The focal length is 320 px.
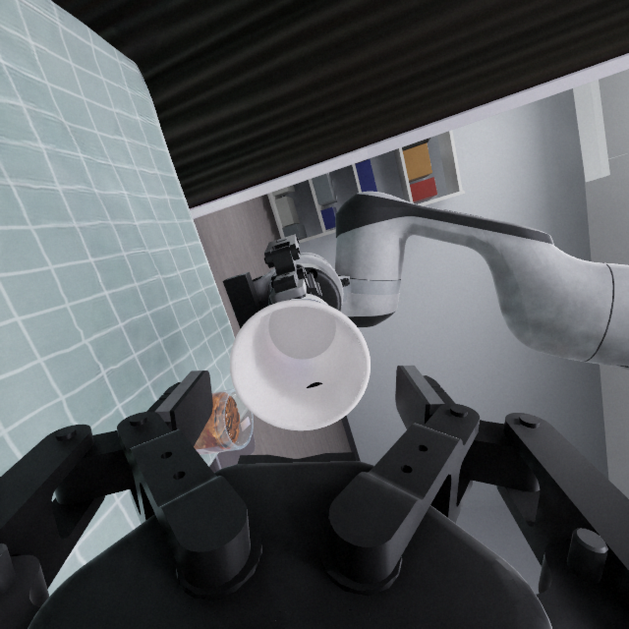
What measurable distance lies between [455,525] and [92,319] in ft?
1.25

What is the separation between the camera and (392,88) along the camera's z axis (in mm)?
648

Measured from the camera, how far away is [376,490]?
0.06 meters

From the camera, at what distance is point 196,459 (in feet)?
0.24

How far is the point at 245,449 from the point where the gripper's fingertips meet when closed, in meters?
0.94

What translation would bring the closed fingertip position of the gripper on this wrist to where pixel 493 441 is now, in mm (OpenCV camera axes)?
(58, 6, -58)

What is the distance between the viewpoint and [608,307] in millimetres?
306

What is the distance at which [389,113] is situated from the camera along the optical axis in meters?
0.68

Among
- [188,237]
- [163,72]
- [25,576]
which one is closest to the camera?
[25,576]

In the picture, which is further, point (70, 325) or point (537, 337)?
point (537, 337)

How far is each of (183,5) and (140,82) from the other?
0.520 ft

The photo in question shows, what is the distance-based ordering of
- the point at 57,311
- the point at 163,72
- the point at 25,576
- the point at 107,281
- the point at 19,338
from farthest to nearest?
the point at 163,72 → the point at 107,281 → the point at 57,311 → the point at 19,338 → the point at 25,576

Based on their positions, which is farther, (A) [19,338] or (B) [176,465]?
(A) [19,338]

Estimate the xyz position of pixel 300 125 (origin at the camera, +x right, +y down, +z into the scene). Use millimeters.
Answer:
(-31, -414, 695)

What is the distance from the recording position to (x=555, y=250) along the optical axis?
13.38 inches

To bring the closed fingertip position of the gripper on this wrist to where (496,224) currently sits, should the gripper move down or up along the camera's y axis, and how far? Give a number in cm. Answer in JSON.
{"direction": "up", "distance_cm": 13.2}

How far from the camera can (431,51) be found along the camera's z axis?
601 millimetres

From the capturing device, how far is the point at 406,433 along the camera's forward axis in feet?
0.27

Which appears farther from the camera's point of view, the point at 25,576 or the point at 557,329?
the point at 557,329

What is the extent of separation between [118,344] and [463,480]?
1.233ft

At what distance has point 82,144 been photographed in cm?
37.6

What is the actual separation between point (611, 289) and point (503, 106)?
0.57 metres

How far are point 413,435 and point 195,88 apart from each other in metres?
0.78

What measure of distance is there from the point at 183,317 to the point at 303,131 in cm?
50.0

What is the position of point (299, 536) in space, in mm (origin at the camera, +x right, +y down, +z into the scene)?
(-3, 43, 61)

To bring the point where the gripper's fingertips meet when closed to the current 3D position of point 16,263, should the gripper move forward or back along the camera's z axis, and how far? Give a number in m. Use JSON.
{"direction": "forward", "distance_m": 0.127}

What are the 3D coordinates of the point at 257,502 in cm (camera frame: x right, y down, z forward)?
(-1.3, 4.1, 6.9)
